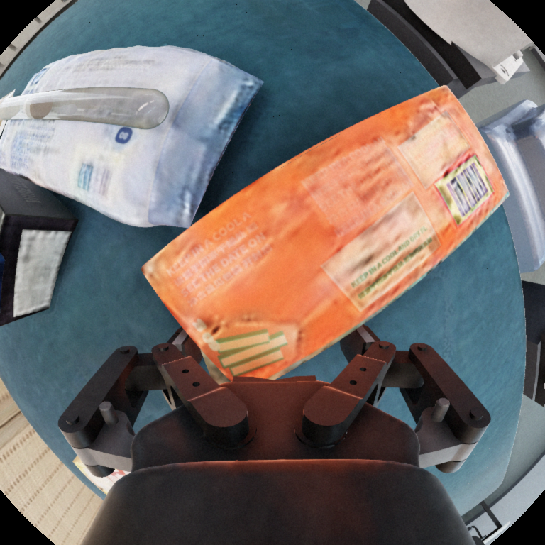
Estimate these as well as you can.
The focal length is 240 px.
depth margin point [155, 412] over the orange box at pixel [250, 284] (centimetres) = 6.6
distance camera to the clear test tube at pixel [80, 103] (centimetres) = 7.0
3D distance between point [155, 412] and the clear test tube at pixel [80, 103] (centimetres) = 23.6
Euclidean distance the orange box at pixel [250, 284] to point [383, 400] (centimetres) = 16.5
